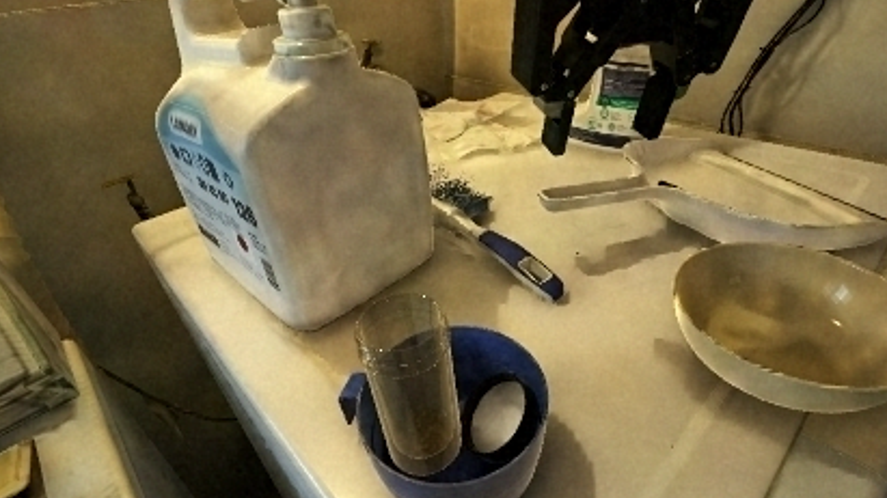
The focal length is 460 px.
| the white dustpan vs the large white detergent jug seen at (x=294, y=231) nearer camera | The large white detergent jug |
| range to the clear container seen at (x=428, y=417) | 237 millimetres |
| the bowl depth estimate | 342 millimetres |
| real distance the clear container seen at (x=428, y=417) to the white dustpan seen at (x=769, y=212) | 428 millimetres |
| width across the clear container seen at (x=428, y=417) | 42 millimetres |
